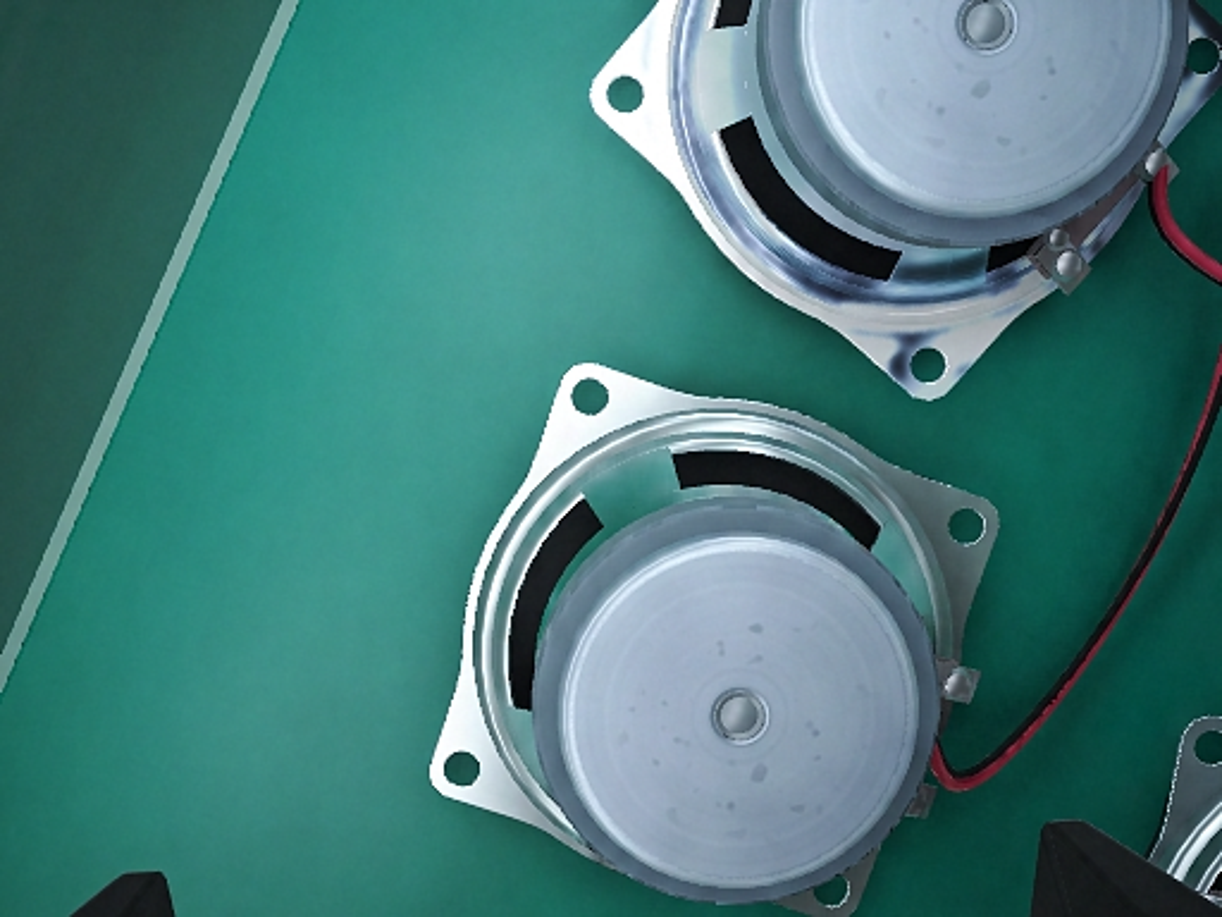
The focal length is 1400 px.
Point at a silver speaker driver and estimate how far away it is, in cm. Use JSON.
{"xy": [719, 552], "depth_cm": 15.5}
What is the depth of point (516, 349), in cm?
18.6
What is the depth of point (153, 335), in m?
0.18
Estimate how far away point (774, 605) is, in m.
0.15
